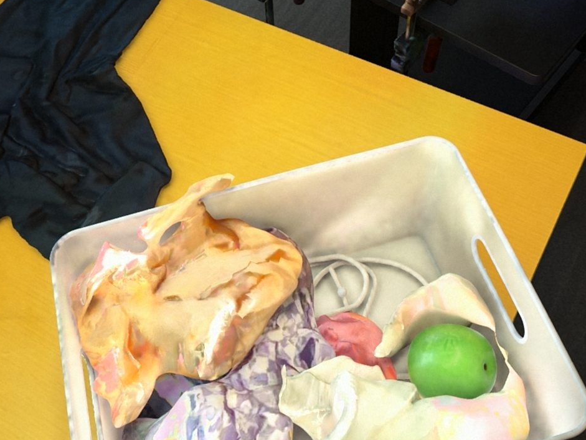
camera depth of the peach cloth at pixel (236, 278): 62 centimetres
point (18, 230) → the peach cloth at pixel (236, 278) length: 33 centimetres
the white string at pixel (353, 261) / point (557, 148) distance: 30 centimetres
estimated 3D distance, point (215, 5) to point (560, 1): 47 centimetres
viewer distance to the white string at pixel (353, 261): 75 centimetres
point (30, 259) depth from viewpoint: 80 centimetres
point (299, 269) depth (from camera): 66 centimetres
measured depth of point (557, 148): 85 centimetres
